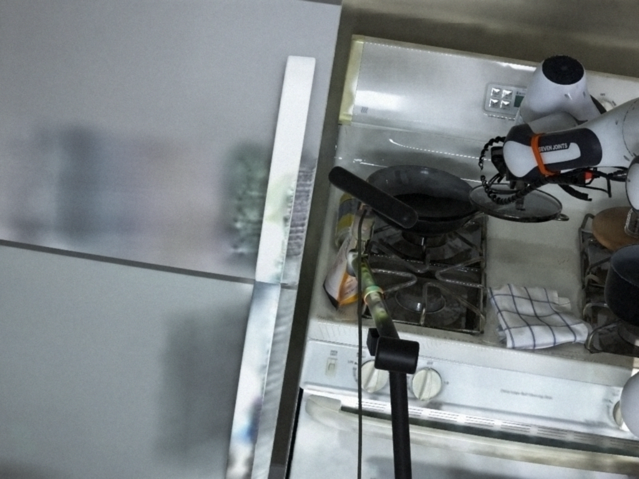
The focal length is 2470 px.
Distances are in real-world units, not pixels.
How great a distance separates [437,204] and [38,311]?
79.8 cm

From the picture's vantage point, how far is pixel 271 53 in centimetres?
377.8

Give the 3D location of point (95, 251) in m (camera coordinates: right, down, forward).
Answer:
(-0.360, 0.020, 3.973)

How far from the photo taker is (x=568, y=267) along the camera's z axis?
4.412 meters

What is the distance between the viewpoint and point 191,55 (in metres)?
3.789

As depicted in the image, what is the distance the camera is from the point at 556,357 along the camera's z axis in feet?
13.529

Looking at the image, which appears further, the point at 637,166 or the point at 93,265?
the point at 93,265

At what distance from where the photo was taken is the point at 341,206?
4.405 m

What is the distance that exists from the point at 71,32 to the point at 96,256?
40.6cm

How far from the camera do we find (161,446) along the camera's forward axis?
414.9 cm

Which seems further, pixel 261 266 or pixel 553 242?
pixel 553 242

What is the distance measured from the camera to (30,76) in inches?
150.78

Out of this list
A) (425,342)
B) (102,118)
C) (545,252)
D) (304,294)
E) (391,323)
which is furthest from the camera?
(304,294)

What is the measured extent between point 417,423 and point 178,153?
0.665 metres

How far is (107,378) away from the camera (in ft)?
13.429

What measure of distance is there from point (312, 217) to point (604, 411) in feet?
3.146

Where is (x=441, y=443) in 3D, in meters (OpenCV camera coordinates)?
(0.204, 0.342, 4.132)

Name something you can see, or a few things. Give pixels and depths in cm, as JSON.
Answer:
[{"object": "checkered white dish towel", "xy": [551, 317], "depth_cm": 421.5}, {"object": "stove knob", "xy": [422, 388], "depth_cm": 412.6}, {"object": "burner grate", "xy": [392, 257], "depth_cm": 429.5}]
